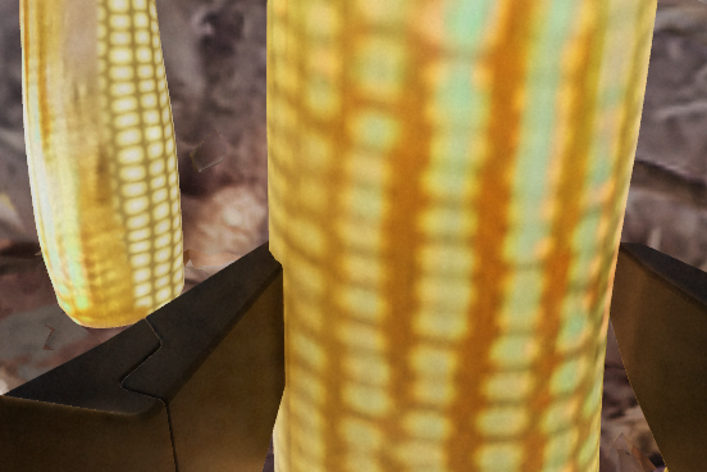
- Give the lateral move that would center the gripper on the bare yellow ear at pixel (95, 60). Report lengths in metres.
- 0.113 m to the left or so.
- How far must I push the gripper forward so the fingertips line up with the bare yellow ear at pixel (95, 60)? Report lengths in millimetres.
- 142 mm more.
